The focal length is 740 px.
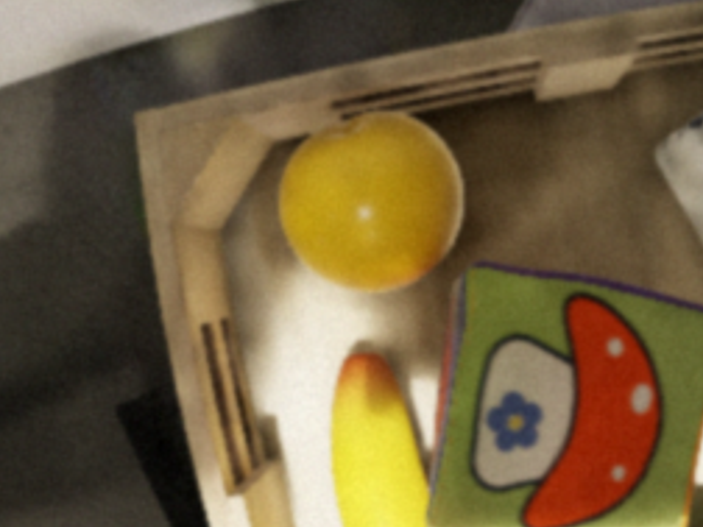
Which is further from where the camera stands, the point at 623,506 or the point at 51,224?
the point at 51,224

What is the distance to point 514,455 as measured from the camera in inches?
7.48

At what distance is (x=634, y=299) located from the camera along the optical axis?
0.19 metres

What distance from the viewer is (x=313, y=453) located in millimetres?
279

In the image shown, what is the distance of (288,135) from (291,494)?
13.8 centimetres

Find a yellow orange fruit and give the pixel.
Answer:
(333, 196)

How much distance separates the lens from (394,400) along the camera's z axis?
25.7 centimetres

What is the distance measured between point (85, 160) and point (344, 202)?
39.15 inches

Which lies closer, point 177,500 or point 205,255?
point 205,255

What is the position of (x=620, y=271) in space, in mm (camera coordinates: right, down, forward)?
(98, 4, 260)

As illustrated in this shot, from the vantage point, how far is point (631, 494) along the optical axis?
0.18m

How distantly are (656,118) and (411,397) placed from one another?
14.0cm

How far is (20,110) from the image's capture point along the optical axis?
3.732 feet

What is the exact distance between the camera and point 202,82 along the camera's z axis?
3.533ft

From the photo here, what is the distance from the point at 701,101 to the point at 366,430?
17.4cm

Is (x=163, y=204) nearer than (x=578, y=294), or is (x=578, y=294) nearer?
(x=578, y=294)

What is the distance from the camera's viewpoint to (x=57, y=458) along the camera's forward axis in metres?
1.12

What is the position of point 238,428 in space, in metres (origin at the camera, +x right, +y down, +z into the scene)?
(-0.041, 0.059, 0.262)
